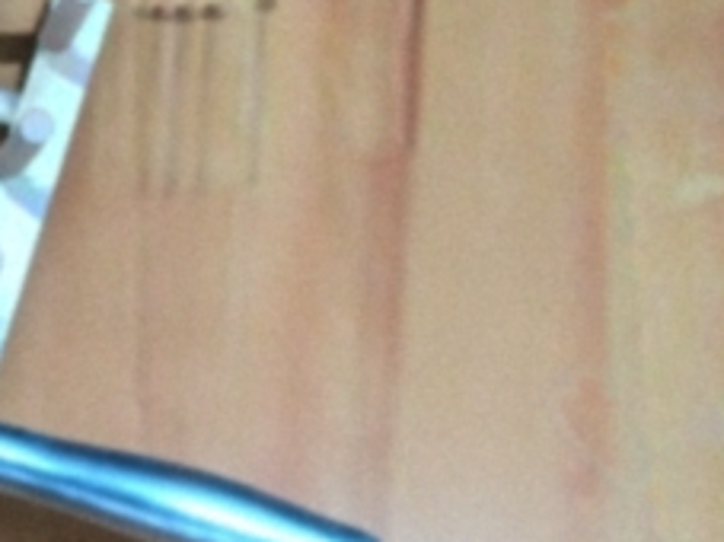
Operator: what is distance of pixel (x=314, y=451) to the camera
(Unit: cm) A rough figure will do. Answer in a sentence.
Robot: It's 116 centimetres away.
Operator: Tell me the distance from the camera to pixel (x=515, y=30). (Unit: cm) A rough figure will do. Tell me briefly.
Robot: 119 centimetres or so.
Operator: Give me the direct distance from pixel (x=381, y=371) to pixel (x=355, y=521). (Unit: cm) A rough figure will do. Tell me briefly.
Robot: Looks like 5 centimetres.
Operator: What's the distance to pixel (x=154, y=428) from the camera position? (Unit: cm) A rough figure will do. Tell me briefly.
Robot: 115 centimetres.
